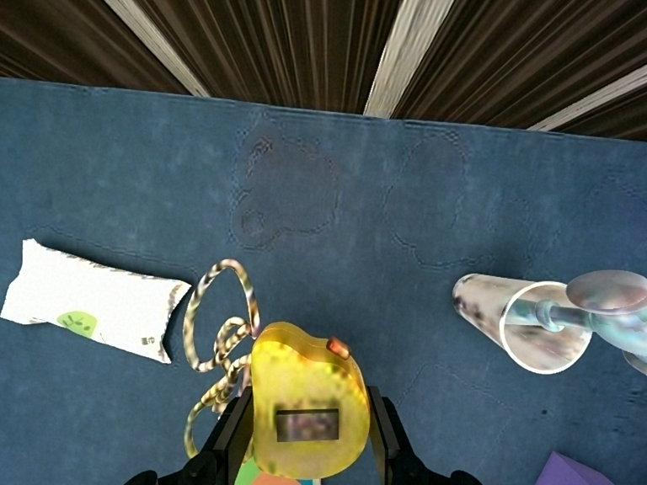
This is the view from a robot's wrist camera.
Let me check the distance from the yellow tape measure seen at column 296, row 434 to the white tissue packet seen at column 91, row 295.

27.1 centimetres

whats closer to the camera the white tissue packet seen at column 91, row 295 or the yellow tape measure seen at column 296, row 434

The yellow tape measure

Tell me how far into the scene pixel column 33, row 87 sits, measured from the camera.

23.4 centimetres

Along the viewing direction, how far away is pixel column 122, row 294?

21.0 centimetres

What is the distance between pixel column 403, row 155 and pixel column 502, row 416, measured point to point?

35.7 centimetres

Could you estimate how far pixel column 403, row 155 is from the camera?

23.4 centimetres

